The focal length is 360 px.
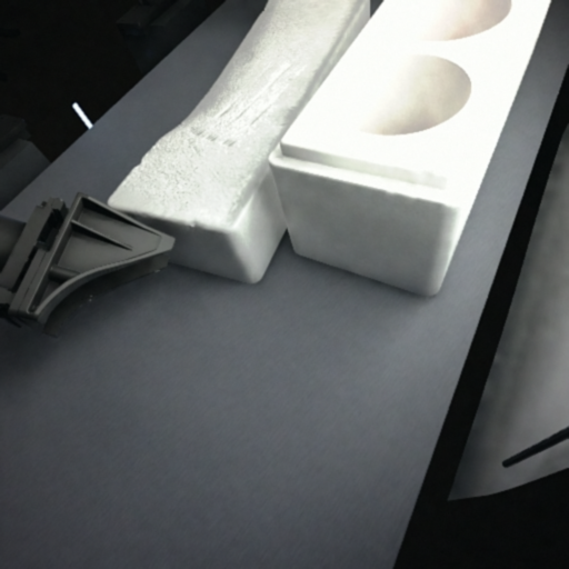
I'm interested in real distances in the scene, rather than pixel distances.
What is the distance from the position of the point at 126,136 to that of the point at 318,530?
0.553 m

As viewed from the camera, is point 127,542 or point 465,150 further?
point 127,542

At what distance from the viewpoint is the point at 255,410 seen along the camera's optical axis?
11.59 inches

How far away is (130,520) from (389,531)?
0.186 meters

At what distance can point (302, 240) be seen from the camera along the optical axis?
1.108 feet

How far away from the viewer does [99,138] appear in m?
0.556

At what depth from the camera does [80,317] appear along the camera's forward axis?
14.99 inches

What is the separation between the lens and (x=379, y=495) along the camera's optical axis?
24.8cm

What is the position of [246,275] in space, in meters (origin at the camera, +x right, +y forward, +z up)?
(-0.036, 0.346, 0.009)

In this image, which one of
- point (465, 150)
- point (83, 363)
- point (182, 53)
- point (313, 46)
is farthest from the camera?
point (182, 53)

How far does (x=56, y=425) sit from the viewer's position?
323mm

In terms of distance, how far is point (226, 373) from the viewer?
0.316 metres

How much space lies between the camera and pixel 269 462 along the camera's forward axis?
0.893 feet

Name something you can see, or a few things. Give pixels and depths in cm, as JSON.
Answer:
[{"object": "foam tray", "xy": [363, 163], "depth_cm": 24.0}]

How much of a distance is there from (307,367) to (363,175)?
0.519 feet

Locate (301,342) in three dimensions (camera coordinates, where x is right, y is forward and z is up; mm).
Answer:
(15, 317, -51)

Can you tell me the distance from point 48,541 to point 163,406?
12.2 cm

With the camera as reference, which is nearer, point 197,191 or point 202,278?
point 197,191
